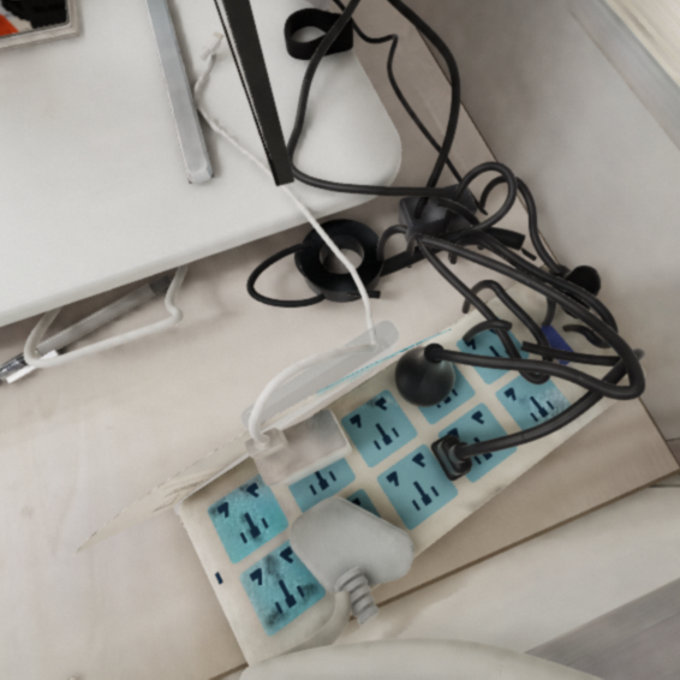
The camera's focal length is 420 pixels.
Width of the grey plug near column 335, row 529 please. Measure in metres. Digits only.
0.050
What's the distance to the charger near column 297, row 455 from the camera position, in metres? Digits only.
0.204
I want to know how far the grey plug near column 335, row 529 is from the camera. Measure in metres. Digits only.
0.209
